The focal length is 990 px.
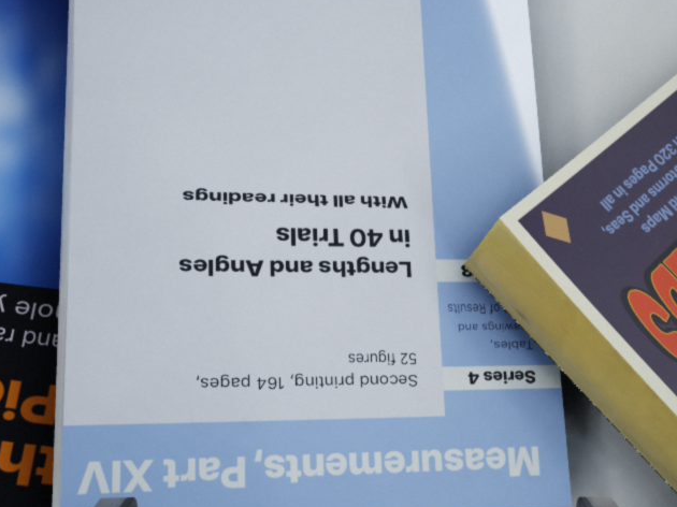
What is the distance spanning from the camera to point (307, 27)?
0.310 meters

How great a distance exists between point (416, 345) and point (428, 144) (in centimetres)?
6.4

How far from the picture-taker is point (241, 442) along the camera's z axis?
0.276 m

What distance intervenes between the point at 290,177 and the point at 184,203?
0.033m

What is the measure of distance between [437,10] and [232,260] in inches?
4.24

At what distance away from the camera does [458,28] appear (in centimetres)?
32.0

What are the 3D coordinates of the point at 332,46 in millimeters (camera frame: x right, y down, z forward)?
(-2, -65, 310)

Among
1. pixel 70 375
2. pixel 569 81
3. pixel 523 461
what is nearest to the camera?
pixel 70 375

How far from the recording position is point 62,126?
318 millimetres

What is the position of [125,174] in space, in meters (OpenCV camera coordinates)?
(-0.062, -0.023, 0.287)

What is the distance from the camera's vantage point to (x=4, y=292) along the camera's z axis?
30.4 centimetres

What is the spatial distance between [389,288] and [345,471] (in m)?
0.055

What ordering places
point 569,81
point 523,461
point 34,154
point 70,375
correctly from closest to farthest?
point 70,375
point 523,461
point 34,154
point 569,81

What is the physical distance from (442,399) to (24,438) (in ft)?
0.404

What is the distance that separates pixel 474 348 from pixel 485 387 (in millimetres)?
12

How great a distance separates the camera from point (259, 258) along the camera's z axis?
290mm

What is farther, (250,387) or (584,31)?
(584,31)

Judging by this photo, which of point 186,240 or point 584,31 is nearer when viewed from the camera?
point 186,240

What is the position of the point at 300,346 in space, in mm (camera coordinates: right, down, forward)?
(-11, 27, 286)

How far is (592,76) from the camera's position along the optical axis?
338 millimetres

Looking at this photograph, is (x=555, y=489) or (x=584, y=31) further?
(x=584, y=31)

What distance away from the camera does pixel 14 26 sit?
0.327 meters

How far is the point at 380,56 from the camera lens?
0.313 meters
